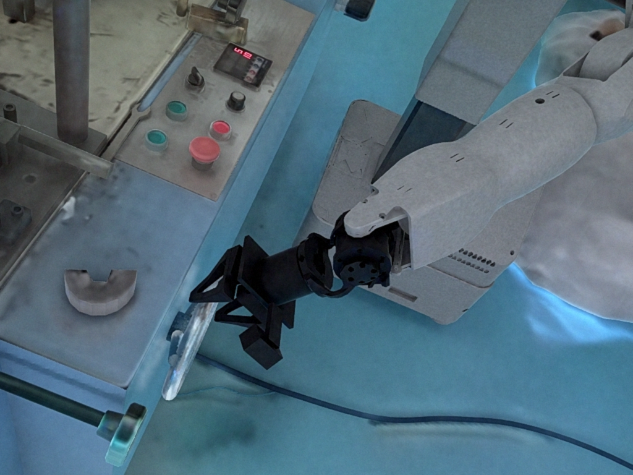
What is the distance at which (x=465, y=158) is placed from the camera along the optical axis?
26.85 inches

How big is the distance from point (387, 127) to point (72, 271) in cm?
126.0

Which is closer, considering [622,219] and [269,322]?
[269,322]

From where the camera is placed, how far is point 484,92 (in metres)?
1.316

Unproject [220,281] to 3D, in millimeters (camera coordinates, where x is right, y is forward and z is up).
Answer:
(-108, 697, -49)

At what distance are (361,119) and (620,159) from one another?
79.9 cm

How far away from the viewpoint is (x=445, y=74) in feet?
4.297

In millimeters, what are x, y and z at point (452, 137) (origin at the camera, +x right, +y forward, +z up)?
(318, 1451, 233)

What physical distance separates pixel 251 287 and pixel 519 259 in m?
1.376

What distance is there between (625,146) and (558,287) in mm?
490

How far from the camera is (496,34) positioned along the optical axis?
1205 mm

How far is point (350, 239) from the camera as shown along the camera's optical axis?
0.644 m

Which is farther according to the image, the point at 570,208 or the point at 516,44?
the point at 570,208

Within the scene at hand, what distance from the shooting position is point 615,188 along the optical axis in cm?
180.1

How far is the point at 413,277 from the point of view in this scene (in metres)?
1.567

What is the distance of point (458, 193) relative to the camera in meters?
0.646

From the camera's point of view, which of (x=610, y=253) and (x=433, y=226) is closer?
(x=433, y=226)
